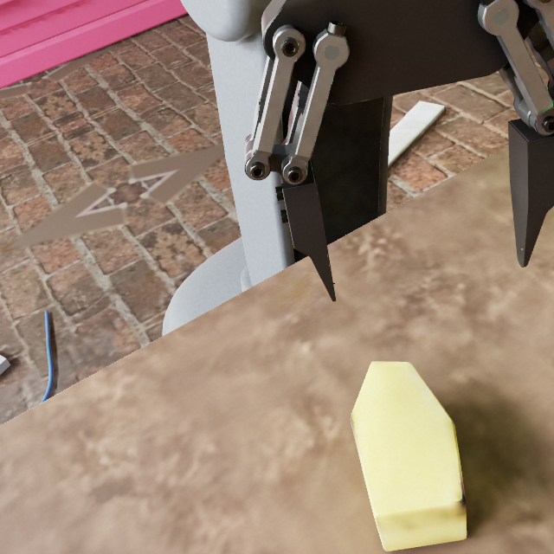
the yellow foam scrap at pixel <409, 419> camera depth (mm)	332
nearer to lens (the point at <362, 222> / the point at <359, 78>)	point at <359, 78>
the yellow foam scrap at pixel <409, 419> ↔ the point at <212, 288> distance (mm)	921
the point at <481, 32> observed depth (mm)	205
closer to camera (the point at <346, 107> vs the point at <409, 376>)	point at <409, 376>
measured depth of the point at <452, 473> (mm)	307
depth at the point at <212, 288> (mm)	1233
